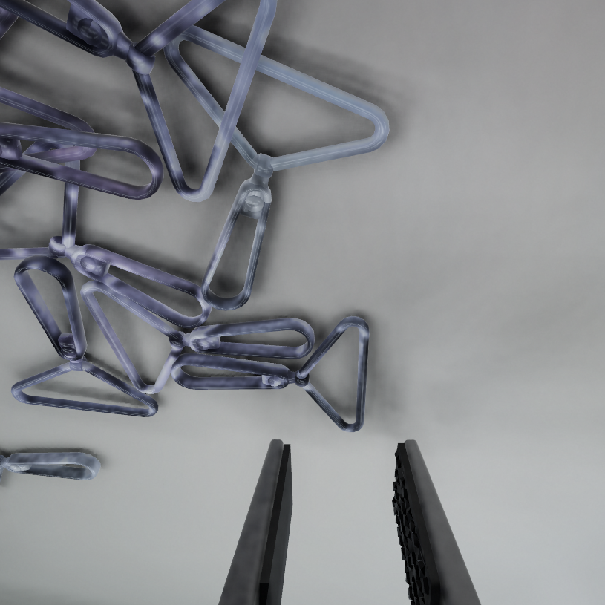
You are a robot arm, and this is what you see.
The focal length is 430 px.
Which of the surface at <564, 574> and the metal hook @ <300, 378> is the camera farther from?
surface at <564, 574>

Give me the range from the camera to the surface at <242, 549>. Answer in cm. Number only.
9.6

Would you say the surface at <416, 549> lies more than 22 centimeters from where the camera is?
no

